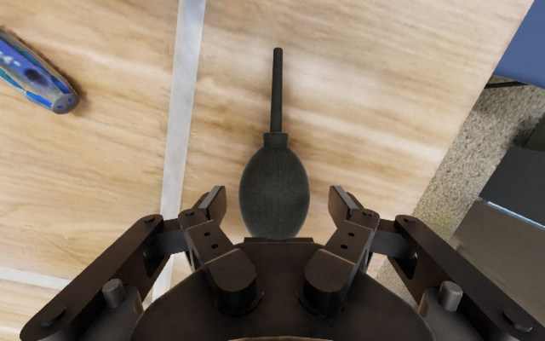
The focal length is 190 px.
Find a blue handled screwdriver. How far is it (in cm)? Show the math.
Pixel: (47, 95)
Edge pixels: (19, 93), (43, 60)
Apparent size = sqrt((43 - 19)^2 + (93 - 60)^2) = 41 px
Real size: about 2.8 cm
Distance from the camera = focal length * real size / apparent size = 190 * 2.8 / 41 = 13.0 cm
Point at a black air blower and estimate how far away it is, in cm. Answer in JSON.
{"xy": [275, 191], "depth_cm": 12.0}
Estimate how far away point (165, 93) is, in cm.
15.2
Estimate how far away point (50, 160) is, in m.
0.172
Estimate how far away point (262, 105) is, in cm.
15.3
